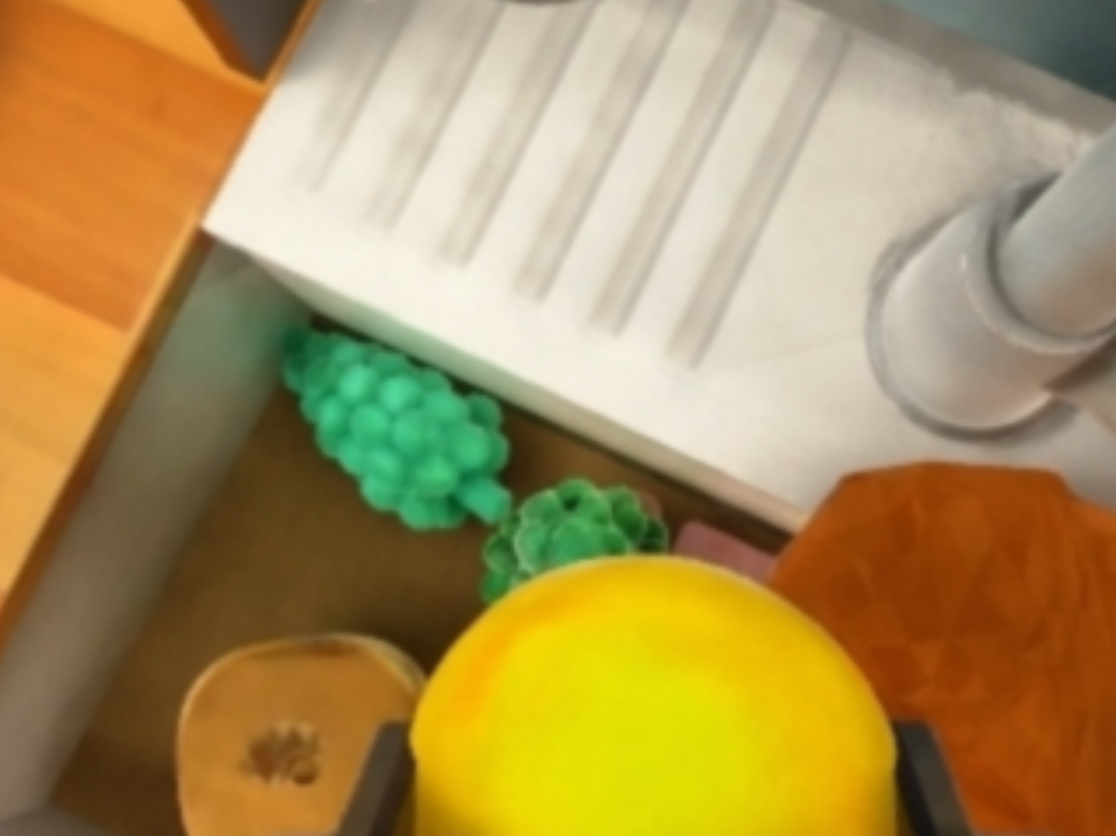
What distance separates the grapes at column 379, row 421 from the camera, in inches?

15.8 inches

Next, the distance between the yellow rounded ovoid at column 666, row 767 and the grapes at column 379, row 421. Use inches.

9.6 inches

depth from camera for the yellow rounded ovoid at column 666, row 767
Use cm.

17.1 centimetres

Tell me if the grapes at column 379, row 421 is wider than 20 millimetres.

yes

